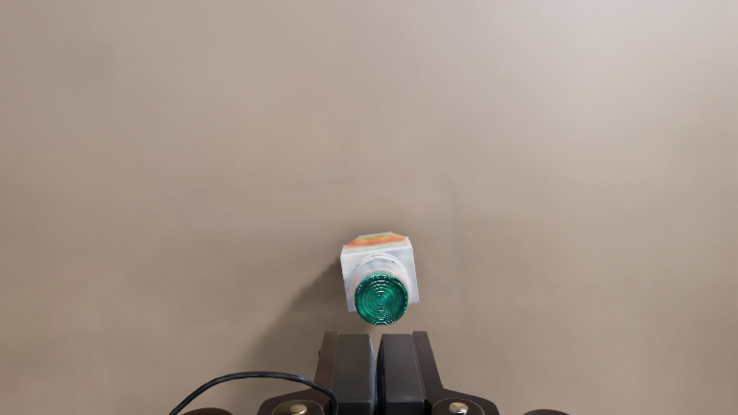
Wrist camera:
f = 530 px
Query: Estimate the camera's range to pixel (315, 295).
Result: About 31.7 centimetres
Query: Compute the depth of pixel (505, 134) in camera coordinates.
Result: About 30.3 centimetres
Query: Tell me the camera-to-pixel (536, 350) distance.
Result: About 32.2 centimetres
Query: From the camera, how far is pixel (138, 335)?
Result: About 32.0 centimetres
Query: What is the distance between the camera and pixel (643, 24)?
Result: About 29.4 centimetres
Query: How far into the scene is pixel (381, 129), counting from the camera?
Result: About 30.3 centimetres
